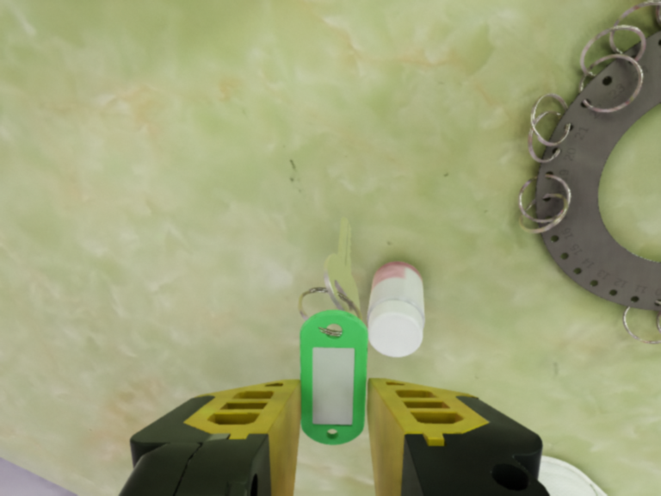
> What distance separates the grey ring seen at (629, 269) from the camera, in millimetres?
Approximately 216 mm
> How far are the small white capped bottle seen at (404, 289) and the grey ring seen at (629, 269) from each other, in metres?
Approximately 0.115 m
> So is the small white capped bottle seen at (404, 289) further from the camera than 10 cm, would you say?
Yes
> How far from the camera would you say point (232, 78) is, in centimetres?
Approximately 21.4 cm
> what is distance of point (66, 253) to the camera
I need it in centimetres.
Approximately 27.7 cm
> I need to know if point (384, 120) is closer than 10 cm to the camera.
No
